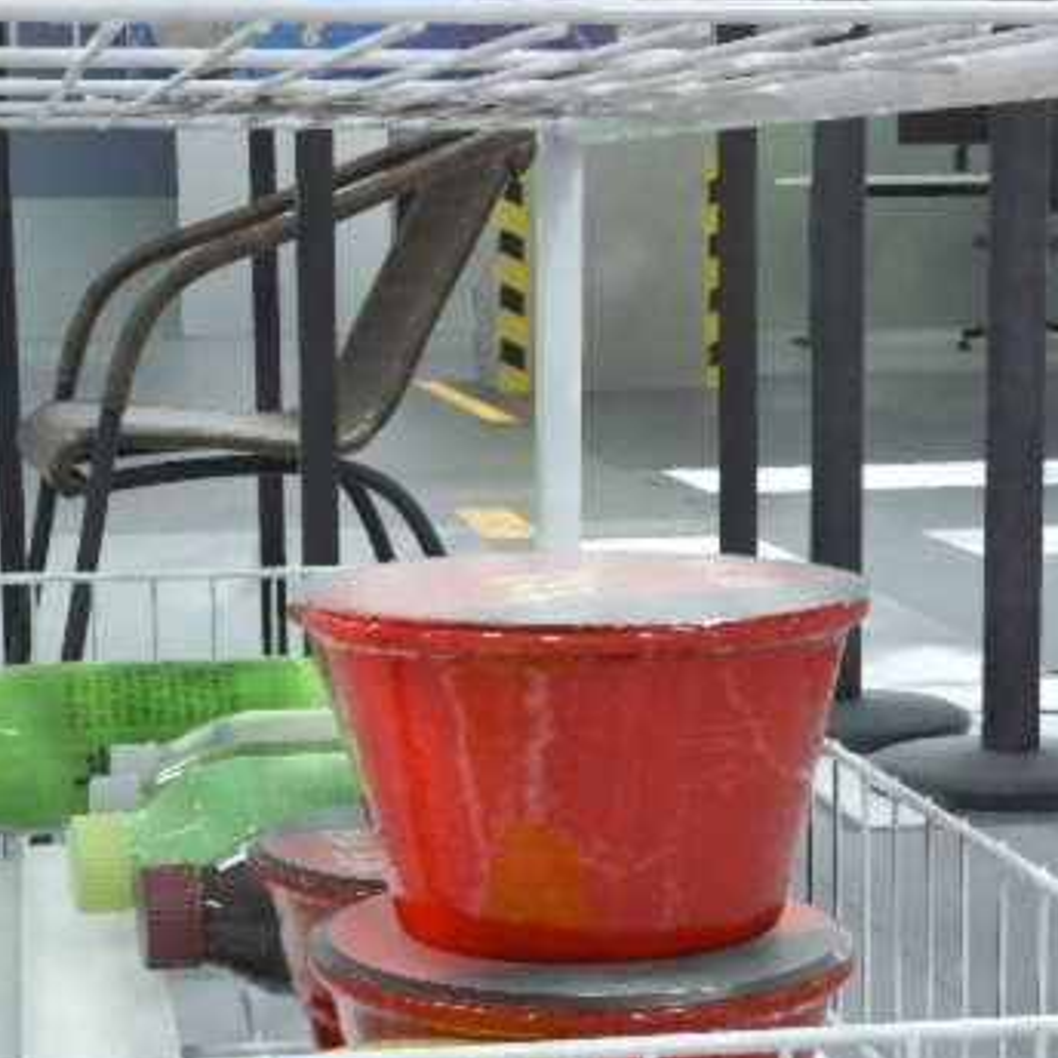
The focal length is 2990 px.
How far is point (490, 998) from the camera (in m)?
0.610
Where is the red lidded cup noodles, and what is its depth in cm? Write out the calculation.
Location: (555, 798)
Opposite edges: (354, 758), (817, 758)
Apparent span = 817 - 354 = 463 px
Real span ≈ 9.8 cm
Depth = focal length * real span / apparent span = 2990 * 9.8 / 463 = 63.3 cm
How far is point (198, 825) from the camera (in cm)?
92.1
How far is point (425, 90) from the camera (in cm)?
80.9
